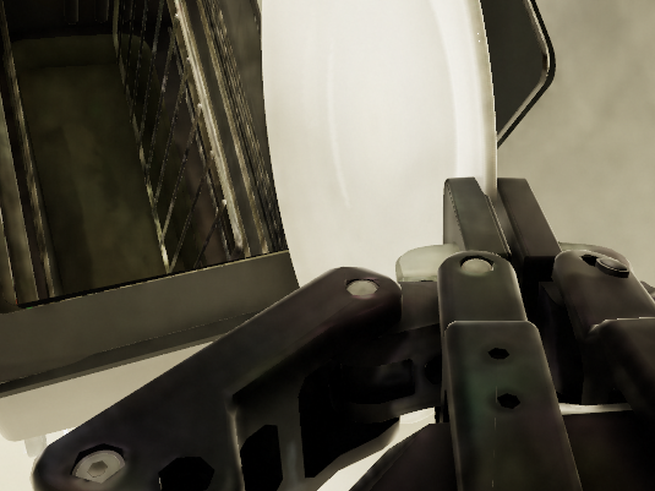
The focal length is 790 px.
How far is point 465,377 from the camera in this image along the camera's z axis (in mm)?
90

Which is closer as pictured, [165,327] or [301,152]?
[301,152]

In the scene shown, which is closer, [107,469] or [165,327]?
[107,469]

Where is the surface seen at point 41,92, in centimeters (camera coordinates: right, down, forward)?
(-20.9, -11.2, 57.9)

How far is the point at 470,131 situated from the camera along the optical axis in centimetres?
16.1

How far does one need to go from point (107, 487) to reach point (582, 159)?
21.1 cm

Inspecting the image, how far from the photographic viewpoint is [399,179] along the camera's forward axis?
0.221m

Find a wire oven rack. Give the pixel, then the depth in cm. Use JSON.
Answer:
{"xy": [179, 7], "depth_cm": 37.3}

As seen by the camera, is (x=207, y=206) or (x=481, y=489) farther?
(x=207, y=206)

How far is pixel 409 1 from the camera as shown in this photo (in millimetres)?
200

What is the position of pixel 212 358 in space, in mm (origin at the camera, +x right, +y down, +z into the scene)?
(-15, 14, 102)

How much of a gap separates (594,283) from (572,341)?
0.012 metres

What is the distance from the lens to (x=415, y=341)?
4.64 inches

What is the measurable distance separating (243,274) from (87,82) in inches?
12.58

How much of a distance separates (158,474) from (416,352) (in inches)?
1.88

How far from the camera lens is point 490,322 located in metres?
0.100

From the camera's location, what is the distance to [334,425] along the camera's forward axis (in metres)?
0.124

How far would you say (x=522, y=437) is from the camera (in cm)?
8.1
